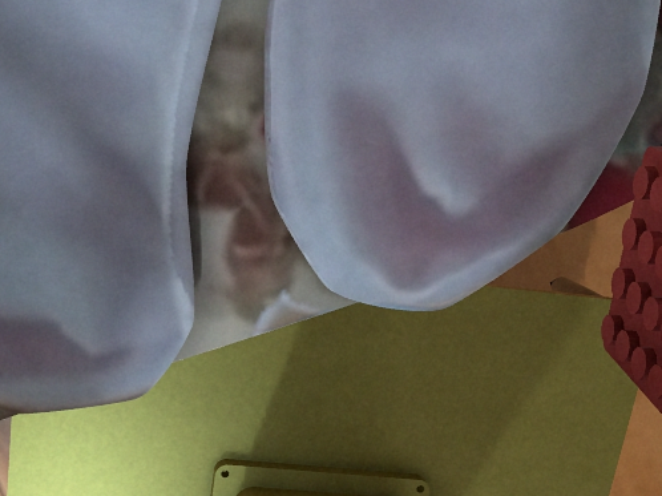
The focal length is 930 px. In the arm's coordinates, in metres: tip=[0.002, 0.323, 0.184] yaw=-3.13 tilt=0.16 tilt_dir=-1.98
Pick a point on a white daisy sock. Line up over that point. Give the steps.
White daisy sock: pixel (76, 177)
Going straight down, the gripper lands at: (173, 129)
Gap right in the image ≈ -0.023 m
Gap up in the image ≈ -0.011 m
Image right, in the arm's axes = (cos(yaw), sin(yaw)) = (cos(-3.13), sin(-3.13)) = (-1.000, -0.012)
Image up, in the arm's axes = (-sin(yaw), cos(yaw)) = (0.012, -1.000)
Move = gap right * image right + gap up * image up = -0.023 * (-1.000, -0.012) + (-0.011) * (0.012, -1.000) = (0.023, 0.011) m
New position = tip + move = (0.002, 0.323) + (0.023, 0.011) = (0.025, 0.334) m
Distance to move = sqrt(0.023^2 + 0.011^2) = 0.025 m
Lined up before moving (within 0.02 m)? 0.025 >= 0.02, so no
